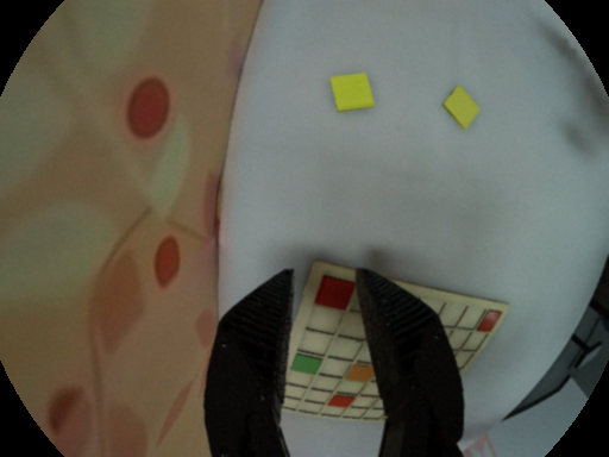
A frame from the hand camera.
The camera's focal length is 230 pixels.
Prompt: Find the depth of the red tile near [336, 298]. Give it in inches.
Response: roughly 6.6 inches

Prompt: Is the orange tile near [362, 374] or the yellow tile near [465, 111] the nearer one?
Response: the yellow tile

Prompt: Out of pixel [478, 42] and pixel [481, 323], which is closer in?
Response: pixel [478, 42]

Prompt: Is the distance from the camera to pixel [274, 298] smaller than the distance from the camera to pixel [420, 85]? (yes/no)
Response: yes

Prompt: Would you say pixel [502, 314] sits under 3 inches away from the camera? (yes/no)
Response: no

